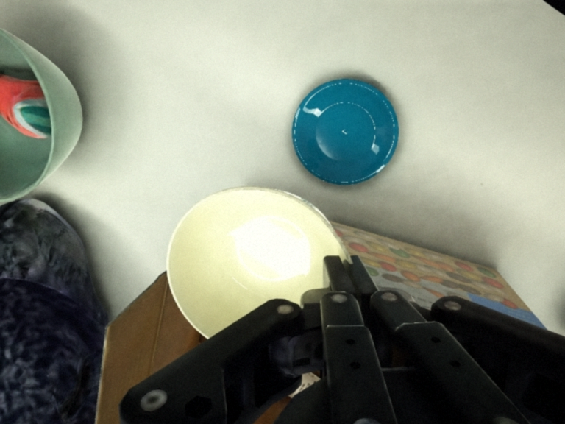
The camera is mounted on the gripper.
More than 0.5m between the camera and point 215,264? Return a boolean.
False

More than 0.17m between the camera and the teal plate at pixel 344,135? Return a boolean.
True

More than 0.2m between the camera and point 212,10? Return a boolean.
True

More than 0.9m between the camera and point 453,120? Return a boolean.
False

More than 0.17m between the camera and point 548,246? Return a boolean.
True

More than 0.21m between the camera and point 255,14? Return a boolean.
True

